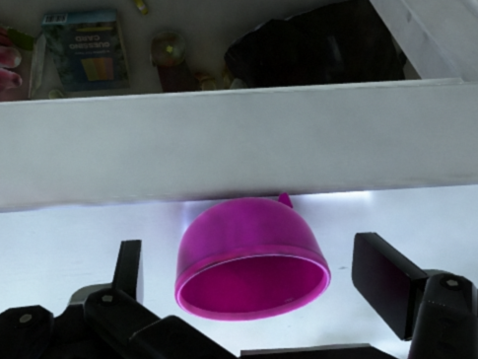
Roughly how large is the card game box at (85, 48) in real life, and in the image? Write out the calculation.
Real span ≈ 10.3 cm
Opposite edges: (83, 11), (88, 90)
Span in pixels = sqrt((88 - 83)^2 + (90 - 11)^2) = 79 px
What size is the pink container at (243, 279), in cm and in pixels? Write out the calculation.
Real span ≈ 5.2 cm
Opposite edges: (176, 269), (320, 248)
Span in pixels = sqrt((320 - 176)^2 + (269 - 248)^2) = 146 px
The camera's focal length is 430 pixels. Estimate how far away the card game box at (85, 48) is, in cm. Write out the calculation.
Depth = focal length * real span / span in pixels = 430 * 10.3 / 79 = 56.1 cm
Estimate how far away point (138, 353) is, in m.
0.090
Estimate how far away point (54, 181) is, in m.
0.176
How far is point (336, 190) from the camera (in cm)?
17.6
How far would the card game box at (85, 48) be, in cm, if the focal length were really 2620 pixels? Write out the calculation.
Depth = focal length * real span / span in pixels = 2620 * 10.3 / 79 = 341.6 cm
